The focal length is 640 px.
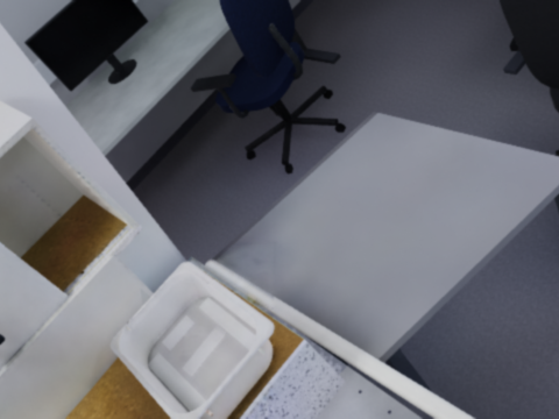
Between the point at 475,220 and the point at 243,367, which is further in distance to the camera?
the point at 475,220

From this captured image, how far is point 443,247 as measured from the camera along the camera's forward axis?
167.6 centimetres

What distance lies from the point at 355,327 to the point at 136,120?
201.8 centimetres

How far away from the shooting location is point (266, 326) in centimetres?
140.3

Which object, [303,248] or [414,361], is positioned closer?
[303,248]

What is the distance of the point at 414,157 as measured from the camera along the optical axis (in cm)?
194.5

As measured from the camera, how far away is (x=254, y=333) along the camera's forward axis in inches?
60.63

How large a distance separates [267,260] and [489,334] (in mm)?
940

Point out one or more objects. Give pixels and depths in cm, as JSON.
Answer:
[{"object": "white plastic bin", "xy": [175, 345], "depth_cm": 165.1}]

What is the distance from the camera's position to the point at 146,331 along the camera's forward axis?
5.498ft

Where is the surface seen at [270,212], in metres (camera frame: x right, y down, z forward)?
(-0.029, 0.010, 2.121)

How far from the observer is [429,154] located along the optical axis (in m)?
1.922

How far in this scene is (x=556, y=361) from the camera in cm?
215.6

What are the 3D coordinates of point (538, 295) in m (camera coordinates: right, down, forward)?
(0.960, 0.317, 2.341)

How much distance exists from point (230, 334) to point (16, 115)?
2.374 ft

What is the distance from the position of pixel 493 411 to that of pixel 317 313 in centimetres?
84.7

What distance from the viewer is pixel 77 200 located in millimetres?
1921

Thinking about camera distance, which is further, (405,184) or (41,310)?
(405,184)
